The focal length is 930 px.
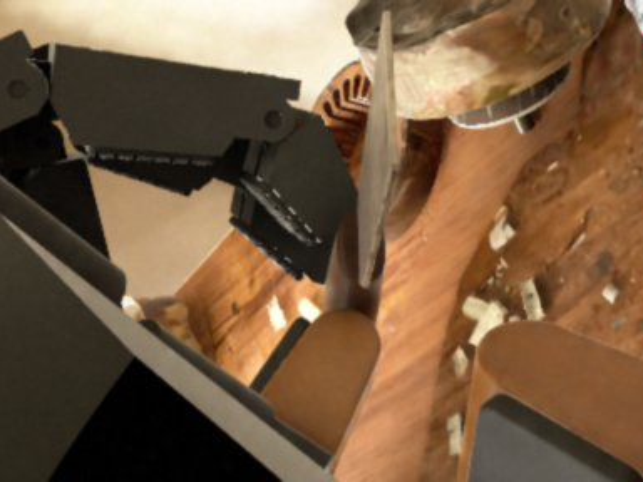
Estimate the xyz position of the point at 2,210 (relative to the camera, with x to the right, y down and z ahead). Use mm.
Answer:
(-37, -4, 107)

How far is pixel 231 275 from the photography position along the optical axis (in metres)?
0.580

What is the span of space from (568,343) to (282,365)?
78mm

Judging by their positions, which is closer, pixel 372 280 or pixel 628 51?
pixel 372 280

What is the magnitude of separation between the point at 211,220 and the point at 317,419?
94.1cm

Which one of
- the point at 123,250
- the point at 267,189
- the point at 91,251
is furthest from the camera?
the point at 123,250

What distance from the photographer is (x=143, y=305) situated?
0.579 metres

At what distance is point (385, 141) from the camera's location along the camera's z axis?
13.1 centimetres

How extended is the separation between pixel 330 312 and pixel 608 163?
0.194 meters

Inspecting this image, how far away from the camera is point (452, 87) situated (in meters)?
0.325

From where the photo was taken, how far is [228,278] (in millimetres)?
583

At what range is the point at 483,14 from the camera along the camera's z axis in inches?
12.11

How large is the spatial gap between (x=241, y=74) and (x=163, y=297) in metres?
0.421

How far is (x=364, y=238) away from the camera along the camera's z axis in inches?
6.60

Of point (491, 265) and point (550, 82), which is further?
point (491, 265)

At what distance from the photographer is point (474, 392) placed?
0.119m

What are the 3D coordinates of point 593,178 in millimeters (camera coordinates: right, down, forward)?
(102, -24, 352)

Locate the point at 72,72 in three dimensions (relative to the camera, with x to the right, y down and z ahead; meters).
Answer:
(-0.049, -0.033, 0.180)

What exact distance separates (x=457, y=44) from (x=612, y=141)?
76mm

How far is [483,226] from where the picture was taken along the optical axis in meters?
0.398

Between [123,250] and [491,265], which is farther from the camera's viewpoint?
[123,250]

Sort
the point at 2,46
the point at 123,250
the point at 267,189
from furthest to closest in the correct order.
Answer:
the point at 123,250, the point at 267,189, the point at 2,46

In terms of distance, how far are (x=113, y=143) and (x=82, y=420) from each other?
174mm
